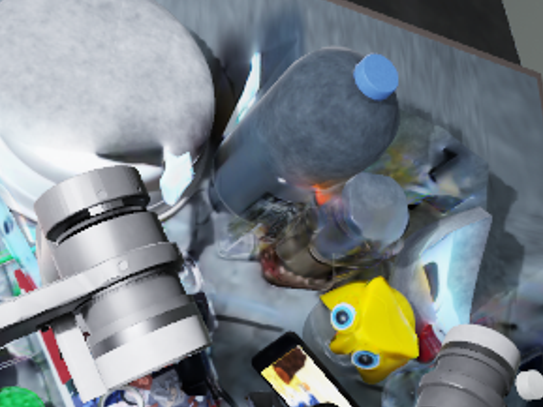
What's the distance between the grey bottle seen at (314, 94) and pixel (115, 45)? Measure in m. Format: JSON -> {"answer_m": 0.249}
How far is the clear jar seen at (337, 241) from me, looking through this camera? Measure in m. Format: JSON -> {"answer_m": 0.742}
At what distance from the camera does the grey bottle seen at (314, 94) appear? Measure in m. Format: JSON -> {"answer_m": 0.705}
